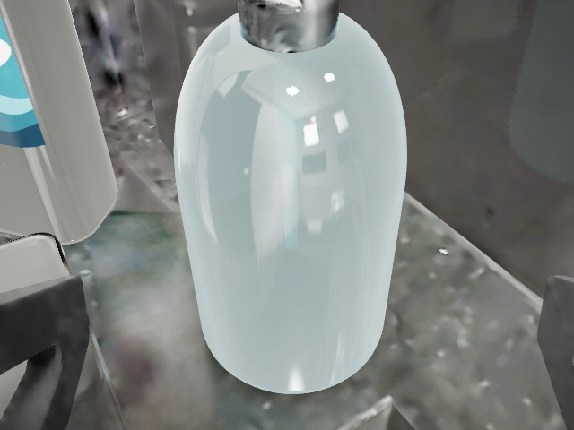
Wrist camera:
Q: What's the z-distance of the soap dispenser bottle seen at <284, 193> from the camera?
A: 17.8 cm
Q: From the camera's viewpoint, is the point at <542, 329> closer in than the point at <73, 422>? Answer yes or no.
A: yes
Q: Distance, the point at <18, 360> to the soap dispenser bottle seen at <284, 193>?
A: 9.7 cm
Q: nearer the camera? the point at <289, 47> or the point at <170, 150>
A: the point at <289, 47>
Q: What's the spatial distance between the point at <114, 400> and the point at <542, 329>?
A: 11.3 cm
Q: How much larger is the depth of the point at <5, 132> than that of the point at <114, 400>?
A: 9.0 cm
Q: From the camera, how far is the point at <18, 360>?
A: 9.3 cm
